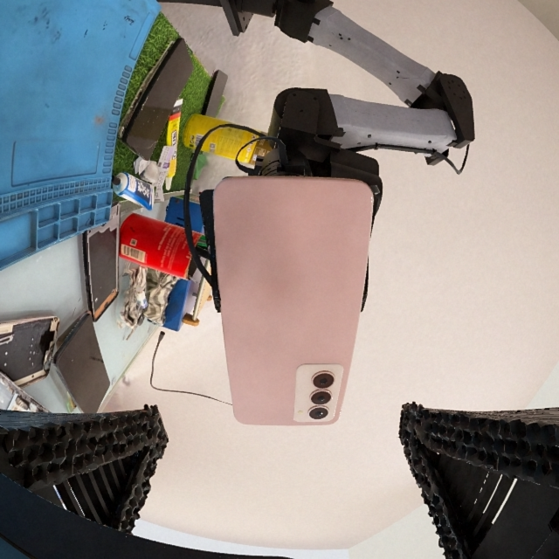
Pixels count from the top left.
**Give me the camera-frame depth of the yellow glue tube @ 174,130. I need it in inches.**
14.2 inches

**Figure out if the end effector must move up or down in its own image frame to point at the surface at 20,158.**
Up

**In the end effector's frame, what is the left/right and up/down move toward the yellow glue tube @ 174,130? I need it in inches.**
6.3 inches left; 10.7 inches up

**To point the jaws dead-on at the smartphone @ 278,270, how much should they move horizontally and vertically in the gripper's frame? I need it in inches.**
0.1 inches left; 2.3 inches up

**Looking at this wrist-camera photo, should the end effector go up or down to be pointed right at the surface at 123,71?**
Up

